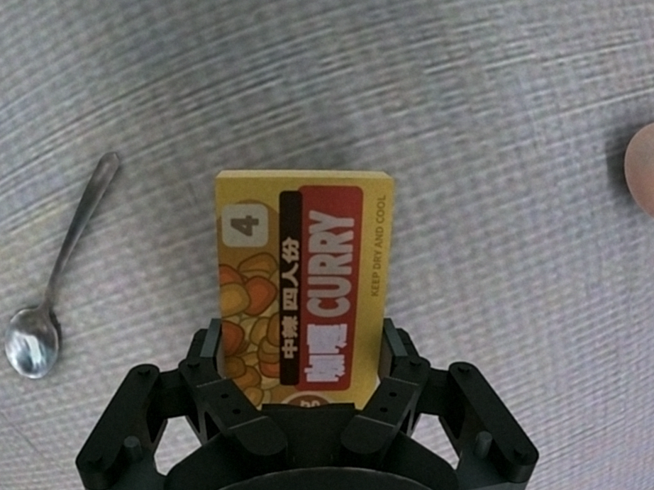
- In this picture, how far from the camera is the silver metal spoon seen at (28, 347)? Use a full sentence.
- The scene depth at the silver metal spoon seen at (28, 347) is 0.256 m.
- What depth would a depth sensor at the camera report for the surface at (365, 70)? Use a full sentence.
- The scene depth at the surface at (365, 70) is 0.230 m.
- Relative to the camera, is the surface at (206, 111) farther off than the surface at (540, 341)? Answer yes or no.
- no
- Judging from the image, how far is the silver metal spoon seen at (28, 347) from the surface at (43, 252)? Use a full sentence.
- The vector from the silver metal spoon seen at (28, 347) to the surface at (43, 252) has a length of 0.072 m.
